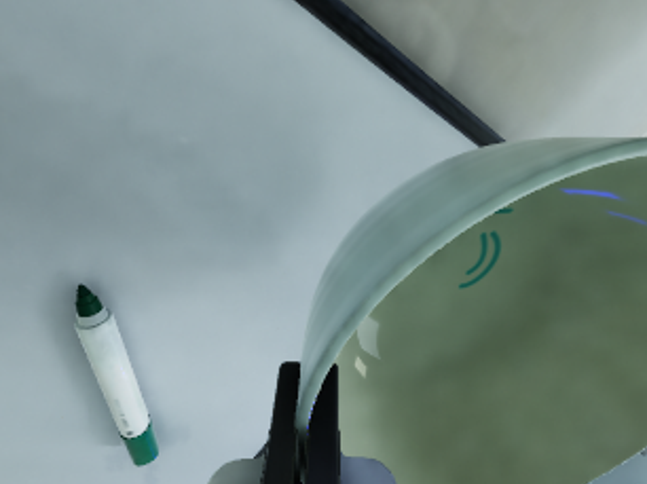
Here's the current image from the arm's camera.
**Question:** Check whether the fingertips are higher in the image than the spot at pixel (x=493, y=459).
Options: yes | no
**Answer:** yes

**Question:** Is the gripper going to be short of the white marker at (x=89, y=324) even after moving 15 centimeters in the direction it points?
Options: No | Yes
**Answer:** No

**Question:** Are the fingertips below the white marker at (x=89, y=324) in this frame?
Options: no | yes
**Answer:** yes

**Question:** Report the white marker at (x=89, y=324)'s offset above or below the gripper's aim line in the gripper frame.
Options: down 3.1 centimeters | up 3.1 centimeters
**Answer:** down 3.1 centimeters

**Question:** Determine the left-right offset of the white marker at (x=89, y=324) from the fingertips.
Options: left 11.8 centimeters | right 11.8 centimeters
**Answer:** left 11.8 centimeters

